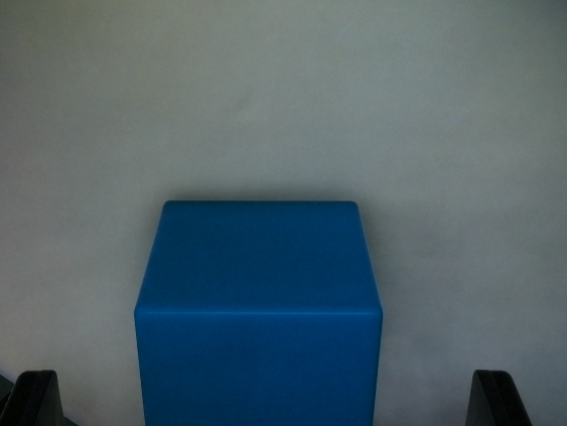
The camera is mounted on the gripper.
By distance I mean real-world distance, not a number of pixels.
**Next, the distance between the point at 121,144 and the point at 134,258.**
About 3.3 cm apart.

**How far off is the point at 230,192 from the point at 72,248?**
Close to 4.6 cm.

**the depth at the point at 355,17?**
The camera is 16.7 cm from the point at 355,17.

